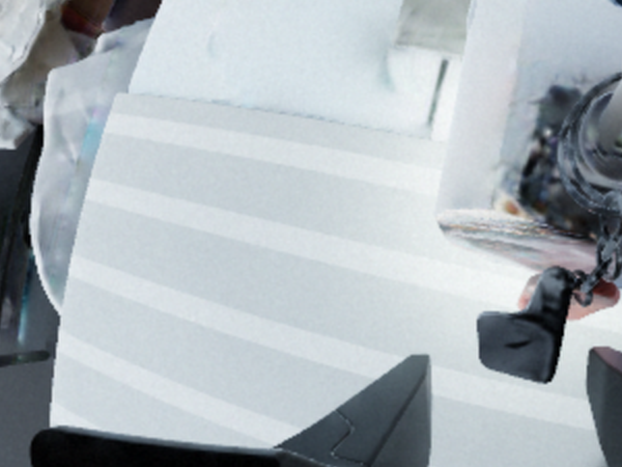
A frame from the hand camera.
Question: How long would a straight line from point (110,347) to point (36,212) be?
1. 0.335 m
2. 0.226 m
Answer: 1

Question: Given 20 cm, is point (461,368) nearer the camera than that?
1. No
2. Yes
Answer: 1

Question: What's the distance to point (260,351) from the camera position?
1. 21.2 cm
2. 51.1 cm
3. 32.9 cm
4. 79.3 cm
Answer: 3

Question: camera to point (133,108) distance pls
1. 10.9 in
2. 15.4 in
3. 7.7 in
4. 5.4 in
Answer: 2

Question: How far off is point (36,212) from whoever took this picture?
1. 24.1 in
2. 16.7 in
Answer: 1

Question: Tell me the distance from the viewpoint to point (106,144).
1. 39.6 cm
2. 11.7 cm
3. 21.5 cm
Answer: 1

